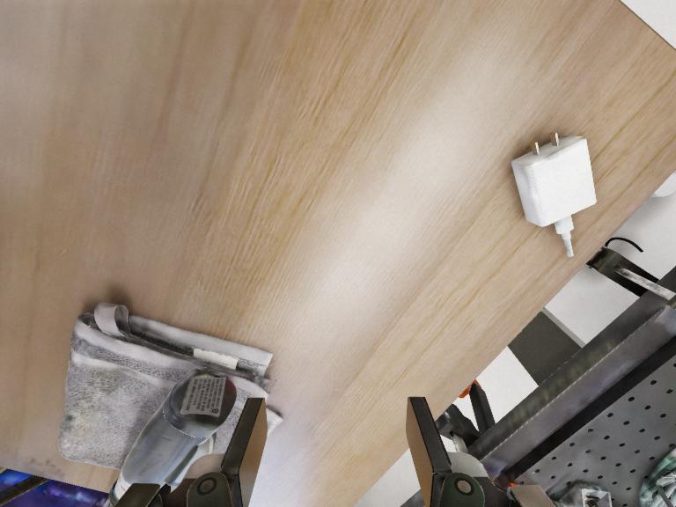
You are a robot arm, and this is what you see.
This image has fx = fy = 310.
<question>Which one's nearer, the spot at (495,273) or the white charger near (547,178)?</question>
<answer>The white charger near (547,178)</answer>
<question>distance camera the spot at (225,82)
In cm, please.</question>
<answer>19.6 cm</answer>
<question>From the spot at (620,407), how far is the white charger near (547,178)? In cm, please.</question>
<answer>26.7 cm</answer>
<question>Compared with the spot at (596,243), is the spot at (267,382) closer to the camera? Answer yes or no.</question>
<answer>No</answer>
